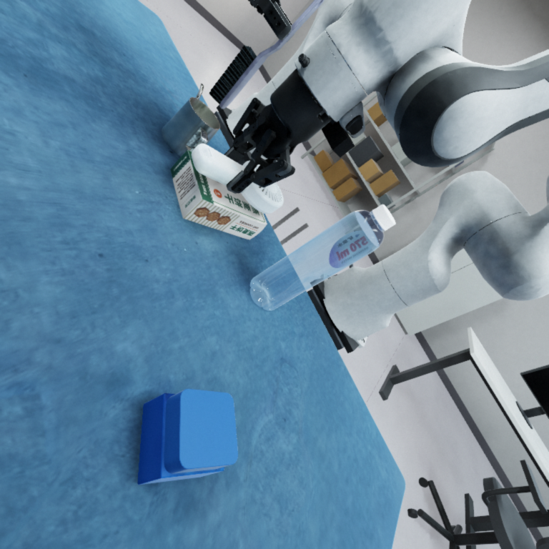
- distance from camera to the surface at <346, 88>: 35 cm
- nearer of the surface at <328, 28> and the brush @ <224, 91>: the surface at <328, 28>
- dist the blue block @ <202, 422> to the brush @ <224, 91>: 47 cm
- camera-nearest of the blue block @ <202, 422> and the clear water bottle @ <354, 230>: the blue block
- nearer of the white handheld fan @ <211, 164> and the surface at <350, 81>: the surface at <350, 81>
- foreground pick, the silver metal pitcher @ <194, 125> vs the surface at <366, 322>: the silver metal pitcher @ <194, 125>
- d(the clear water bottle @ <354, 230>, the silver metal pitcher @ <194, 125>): 31 cm
